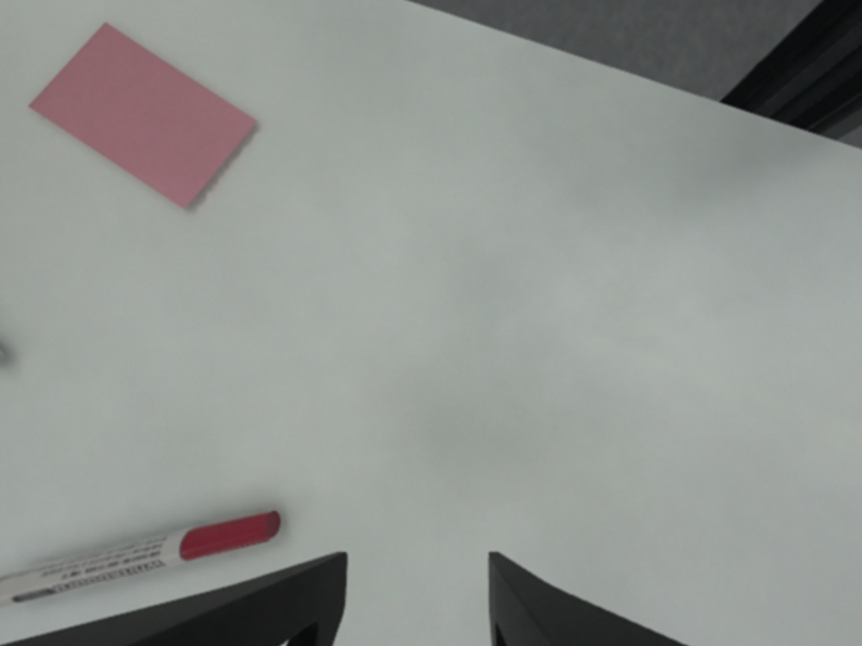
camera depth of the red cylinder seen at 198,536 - 6.0 in
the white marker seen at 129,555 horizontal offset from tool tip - left 6.5 in
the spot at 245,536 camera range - 6.0 in
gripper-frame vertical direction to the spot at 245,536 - down
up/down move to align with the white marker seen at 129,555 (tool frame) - down 1.6 in
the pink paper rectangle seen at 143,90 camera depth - 7.3 in
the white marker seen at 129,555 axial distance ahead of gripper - 3.2 in
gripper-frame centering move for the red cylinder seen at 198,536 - left 5.2 in; down 1.3 in
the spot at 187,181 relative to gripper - left 6.5 in; up 7.0 in; forward 3.3 in
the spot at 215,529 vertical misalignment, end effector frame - down 1.2 in
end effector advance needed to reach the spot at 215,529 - 3.3 in
